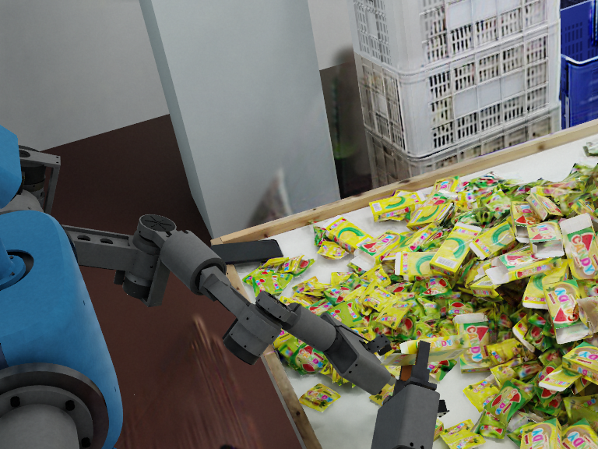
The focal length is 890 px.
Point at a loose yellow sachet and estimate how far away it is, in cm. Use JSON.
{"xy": [318, 396], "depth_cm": 156.8}
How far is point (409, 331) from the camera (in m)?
1.629
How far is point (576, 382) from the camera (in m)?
1.343
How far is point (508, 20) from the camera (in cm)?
284.7
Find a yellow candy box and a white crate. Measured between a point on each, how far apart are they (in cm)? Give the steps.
Yellow candy box: at (346, 234), depth ~ 193.7 cm
White crate: at (469, 86), depth ~ 288.9 cm
Offset across the image ~ 65.0 cm
Depth offset = 288.9 - 193.7 = 95.2 cm
Straight-line distance = sqrt(offset across the image**2 + depth offset**2) = sqrt(65.0**2 + 95.2**2) = 115.3 cm
